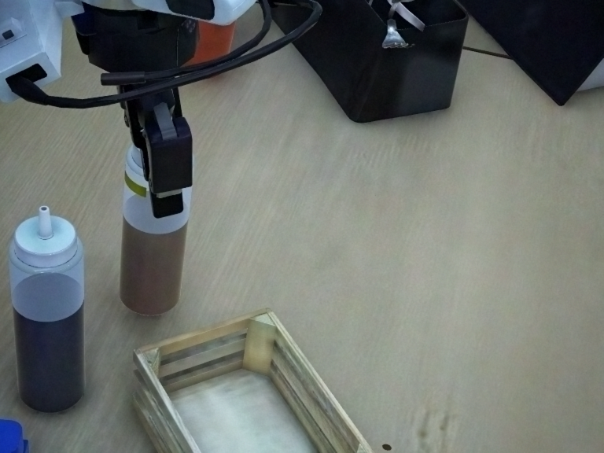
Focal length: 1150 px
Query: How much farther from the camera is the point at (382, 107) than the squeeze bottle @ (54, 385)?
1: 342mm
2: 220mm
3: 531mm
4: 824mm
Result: 1: 342mm
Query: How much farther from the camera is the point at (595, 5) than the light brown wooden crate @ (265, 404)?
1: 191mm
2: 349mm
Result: 2: 349mm
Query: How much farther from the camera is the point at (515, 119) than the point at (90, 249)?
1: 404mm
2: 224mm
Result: 2: 224mm
